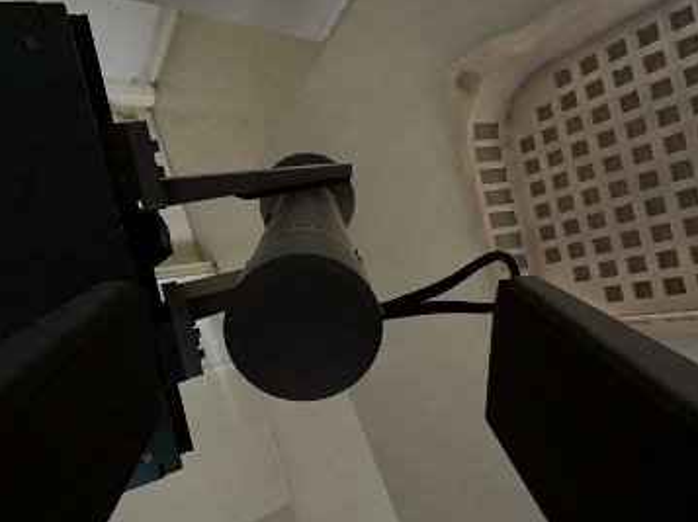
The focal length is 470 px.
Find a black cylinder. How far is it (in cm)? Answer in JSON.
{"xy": [305, 300], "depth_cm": 7.8}
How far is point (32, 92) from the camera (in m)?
0.127
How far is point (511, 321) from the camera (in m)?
0.067
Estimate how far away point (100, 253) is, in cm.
14.2
